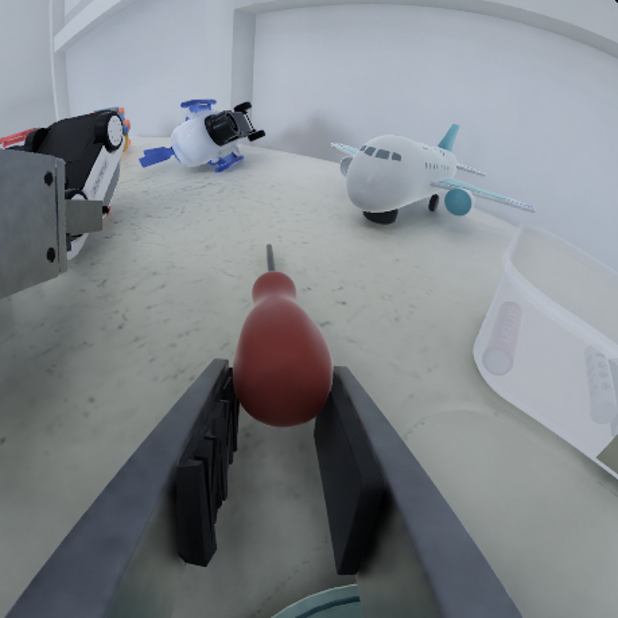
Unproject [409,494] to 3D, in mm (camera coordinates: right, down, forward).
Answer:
(12, 21, 34)

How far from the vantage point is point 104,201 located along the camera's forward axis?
21.1 cm

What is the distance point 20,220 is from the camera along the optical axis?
7.3 centimetres

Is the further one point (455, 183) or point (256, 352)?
point (455, 183)

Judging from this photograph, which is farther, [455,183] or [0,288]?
[455,183]

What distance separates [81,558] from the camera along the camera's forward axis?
18 mm

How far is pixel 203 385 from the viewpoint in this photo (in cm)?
6.3

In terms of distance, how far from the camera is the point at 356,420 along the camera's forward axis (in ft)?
0.181

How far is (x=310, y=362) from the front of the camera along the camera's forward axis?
2.46 inches

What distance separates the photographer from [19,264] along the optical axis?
0.074 metres

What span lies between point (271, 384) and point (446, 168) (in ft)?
0.974

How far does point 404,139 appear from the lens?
225mm

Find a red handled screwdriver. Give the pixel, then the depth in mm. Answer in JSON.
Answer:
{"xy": [278, 364], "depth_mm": 61}

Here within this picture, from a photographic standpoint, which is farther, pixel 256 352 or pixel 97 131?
pixel 97 131

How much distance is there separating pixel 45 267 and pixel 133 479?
0.094m

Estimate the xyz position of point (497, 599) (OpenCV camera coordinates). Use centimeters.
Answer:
(1.7, 2.4, 1.8)

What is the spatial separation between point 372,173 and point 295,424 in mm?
193
